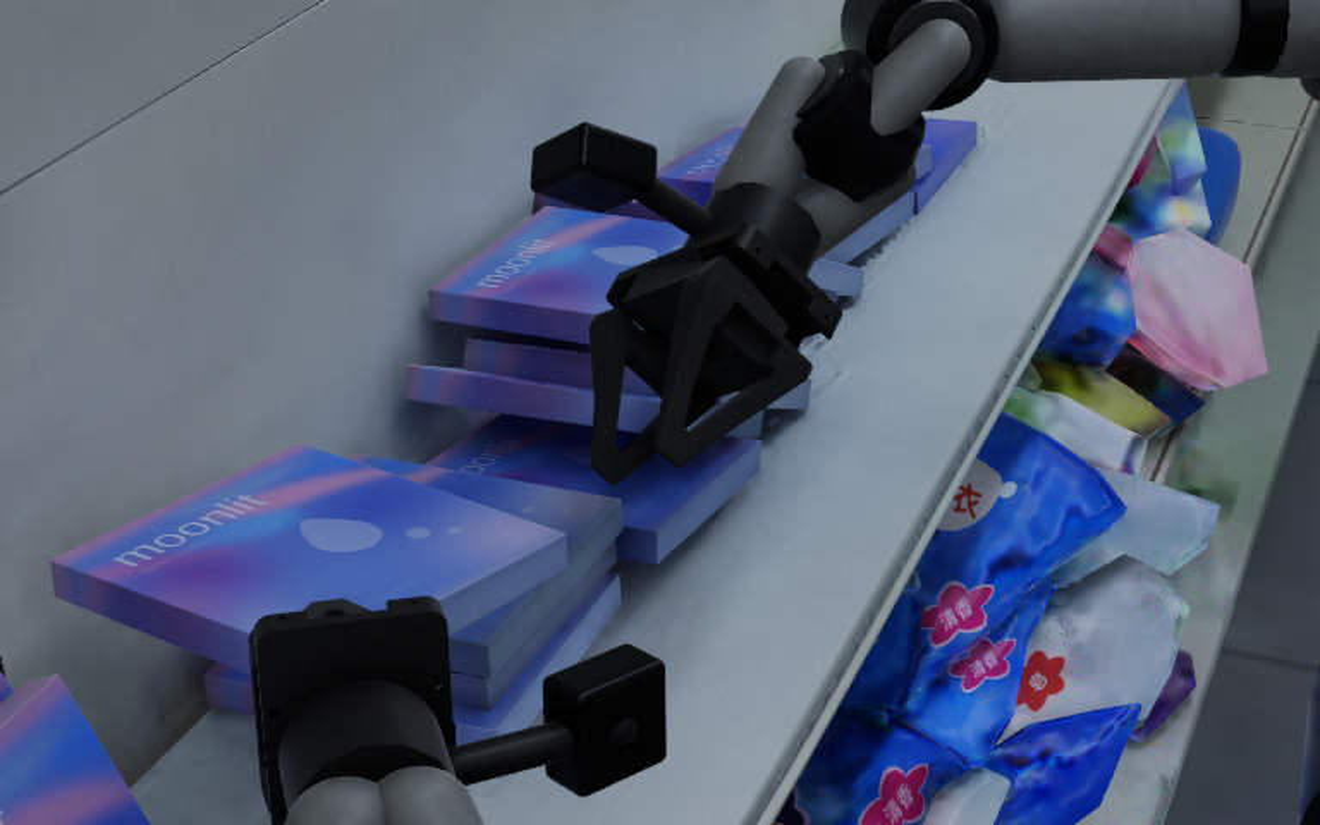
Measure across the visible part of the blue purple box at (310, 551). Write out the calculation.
Real span ≈ 18.7 cm
Endpoints: (61, 599), (510, 514)
Apparent span = √((510 - 61)² + (599 - 514)²) = 457 px
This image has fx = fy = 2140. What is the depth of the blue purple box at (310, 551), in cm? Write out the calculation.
Depth = focal length · real span / apparent span = 2140 · 18.7 / 457 = 87.6 cm
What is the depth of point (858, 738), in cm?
151.3
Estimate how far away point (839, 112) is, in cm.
96.9
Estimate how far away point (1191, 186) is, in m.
2.42
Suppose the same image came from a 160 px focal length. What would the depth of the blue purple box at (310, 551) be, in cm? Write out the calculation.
Depth = focal length · real span / apparent span = 160 · 18.7 / 457 = 6.5 cm
